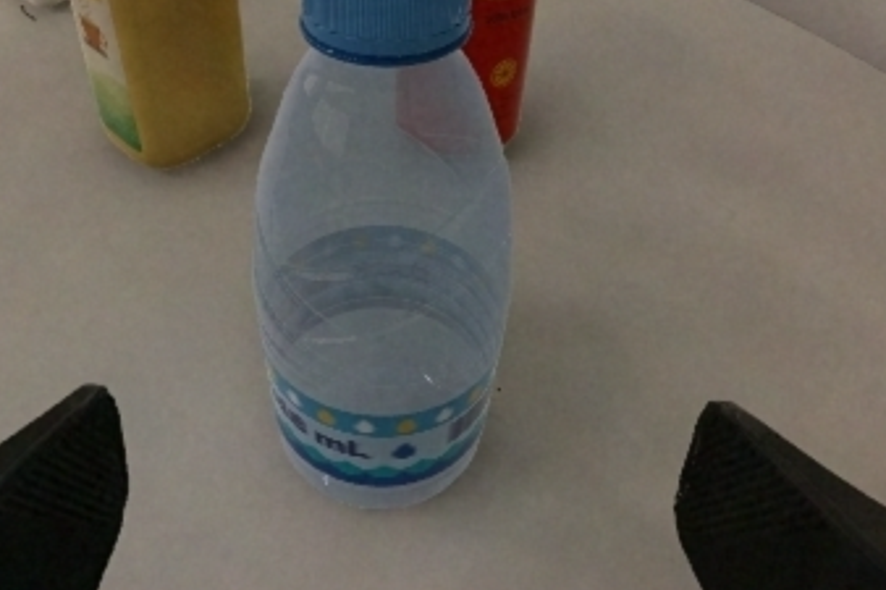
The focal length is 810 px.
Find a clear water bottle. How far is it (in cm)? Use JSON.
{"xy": [342, 221], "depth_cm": 15.5}
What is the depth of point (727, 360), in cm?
27.6
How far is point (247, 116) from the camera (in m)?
0.356
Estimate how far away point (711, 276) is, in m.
0.302
